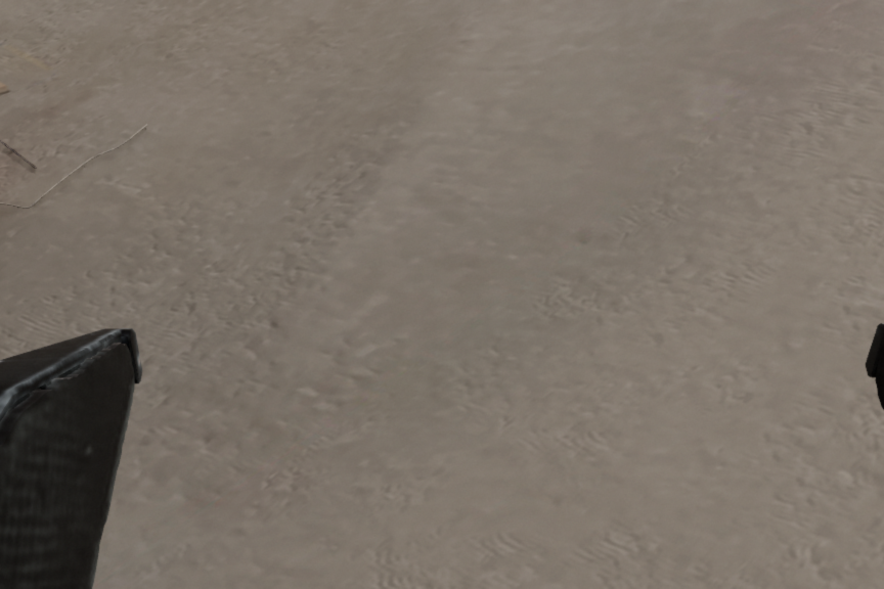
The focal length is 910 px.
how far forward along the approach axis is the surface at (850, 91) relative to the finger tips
About 22.4cm
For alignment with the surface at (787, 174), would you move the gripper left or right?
Right
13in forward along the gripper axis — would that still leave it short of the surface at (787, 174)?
No
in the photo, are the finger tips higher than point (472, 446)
Yes
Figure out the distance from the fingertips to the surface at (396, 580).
About 13.7cm
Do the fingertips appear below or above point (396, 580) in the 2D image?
Above
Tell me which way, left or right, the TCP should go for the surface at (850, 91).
Right
